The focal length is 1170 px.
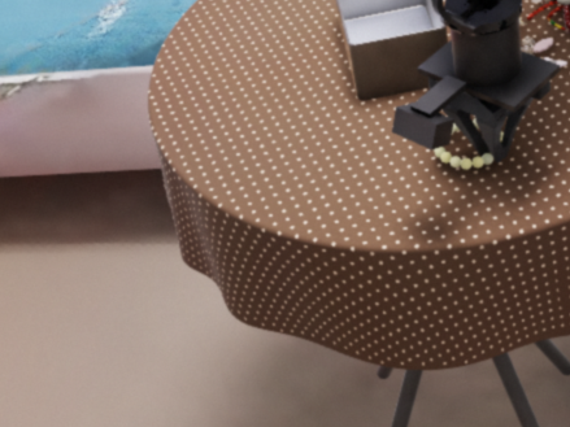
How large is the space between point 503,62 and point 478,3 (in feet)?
0.17

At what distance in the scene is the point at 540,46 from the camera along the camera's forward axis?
1.16 m

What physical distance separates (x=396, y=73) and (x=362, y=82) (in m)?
0.03

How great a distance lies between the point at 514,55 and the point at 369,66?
20.5 cm

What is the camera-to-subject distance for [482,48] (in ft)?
3.07

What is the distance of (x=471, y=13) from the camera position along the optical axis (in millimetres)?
935

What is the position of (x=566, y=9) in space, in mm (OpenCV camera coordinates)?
(289, -210, 1184)

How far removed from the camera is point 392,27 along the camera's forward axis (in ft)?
4.05

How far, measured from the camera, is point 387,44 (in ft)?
3.64

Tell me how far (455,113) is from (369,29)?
27.6 centimetres

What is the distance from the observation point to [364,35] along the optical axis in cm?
123.3

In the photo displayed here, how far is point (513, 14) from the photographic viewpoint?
3.017ft

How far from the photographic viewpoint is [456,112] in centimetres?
99.1

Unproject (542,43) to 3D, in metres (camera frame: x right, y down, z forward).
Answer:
(0.259, -0.171, 1.161)

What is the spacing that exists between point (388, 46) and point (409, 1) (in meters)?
0.16

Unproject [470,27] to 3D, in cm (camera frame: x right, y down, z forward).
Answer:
(14.6, -14.6, 91.3)

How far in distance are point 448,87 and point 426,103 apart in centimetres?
2.6

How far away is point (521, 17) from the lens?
1.20 m
